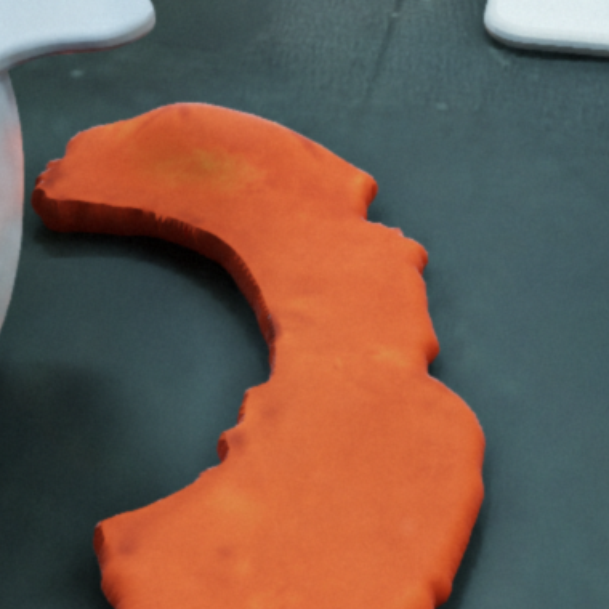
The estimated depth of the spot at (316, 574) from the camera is 11.6 cm.
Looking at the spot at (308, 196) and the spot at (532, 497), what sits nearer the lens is the spot at (532, 497).
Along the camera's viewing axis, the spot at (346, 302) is 14.6 cm out.
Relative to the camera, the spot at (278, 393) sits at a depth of 13.4 cm.
